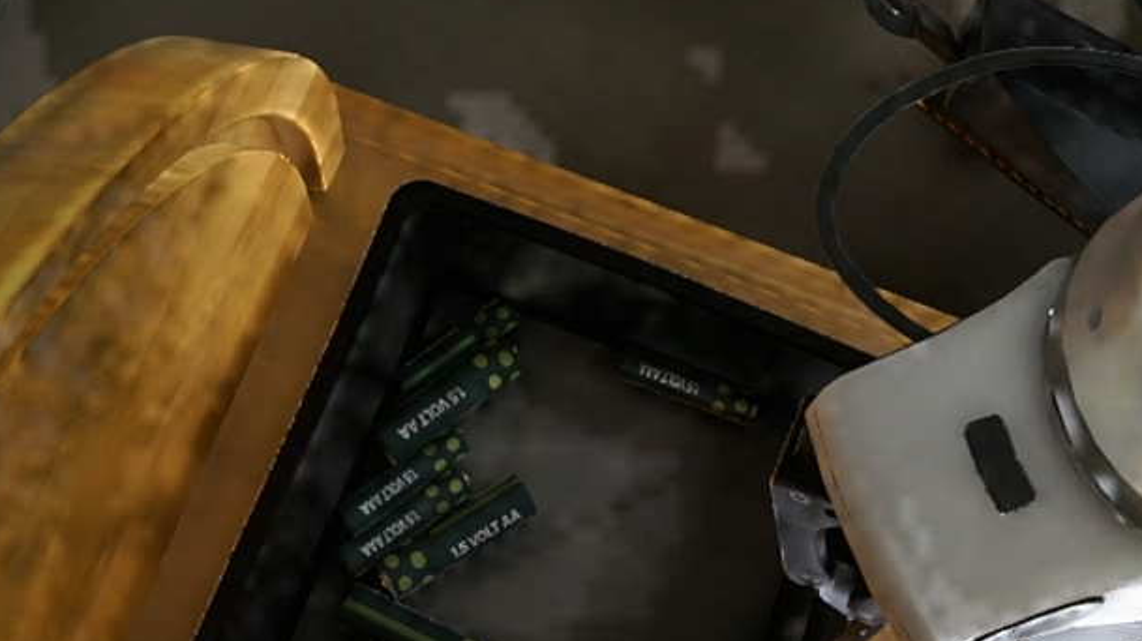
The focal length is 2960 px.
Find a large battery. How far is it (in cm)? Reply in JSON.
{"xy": [430, 553], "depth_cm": 88.9}
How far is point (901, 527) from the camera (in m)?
0.635
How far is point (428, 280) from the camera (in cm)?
93.2
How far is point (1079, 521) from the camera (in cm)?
63.8
